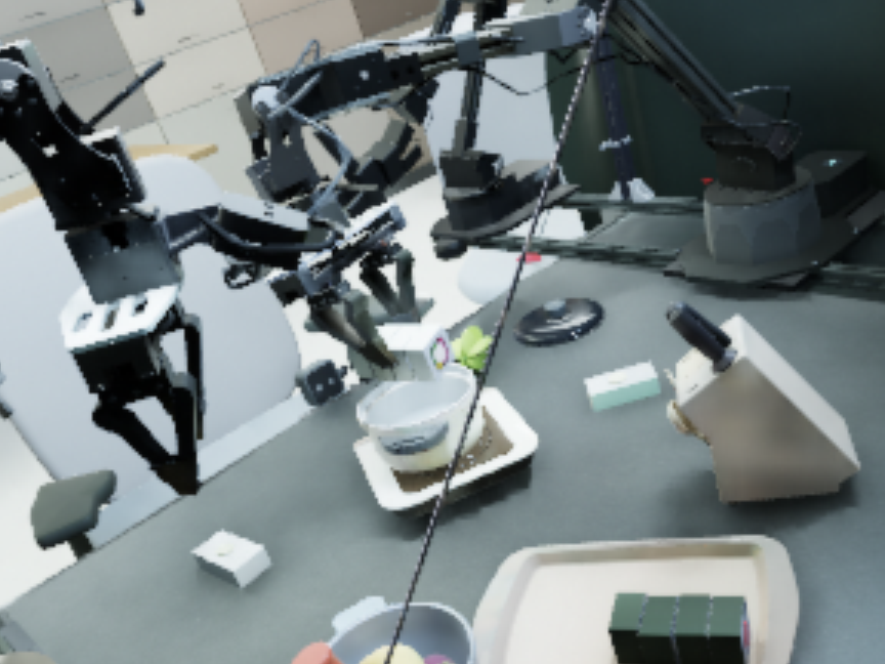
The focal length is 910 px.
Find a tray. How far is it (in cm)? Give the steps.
Position in the image: (548, 631)
Edges: (476, 611), (798, 611)
Size in the image = 798 - 476 = 322 px
Actual size ~ 23.4 cm
Depth = focal length * actual size / size in the image = 910 * 23.4 / 322 = 66.1 cm
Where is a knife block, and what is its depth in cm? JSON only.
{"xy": [782, 447], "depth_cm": 69.5}
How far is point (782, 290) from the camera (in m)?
1.01
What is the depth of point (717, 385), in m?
0.67
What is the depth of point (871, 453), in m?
0.75
